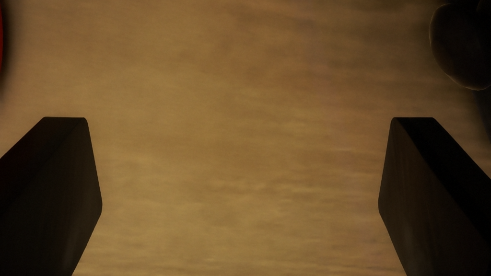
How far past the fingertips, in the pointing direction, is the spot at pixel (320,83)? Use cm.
6.0 centimeters in the pointing direction.
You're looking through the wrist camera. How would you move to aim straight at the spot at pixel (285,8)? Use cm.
1.4 centimeters to the right and 1.9 centimeters up in the tool frame.
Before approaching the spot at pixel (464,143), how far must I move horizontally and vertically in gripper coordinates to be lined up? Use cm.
In the gripper frame, pointing the fingers straight at the spot at pixel (464,143) calls for a shift of 8.4 centimeters to the right and 3.1 centimeters down.
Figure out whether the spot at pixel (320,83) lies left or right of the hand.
Confirmed: right.
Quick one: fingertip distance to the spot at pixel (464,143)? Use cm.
Around 11.1 centimeters, I'd say.
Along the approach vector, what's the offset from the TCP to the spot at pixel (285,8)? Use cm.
Around 6.1 centimeters forward.
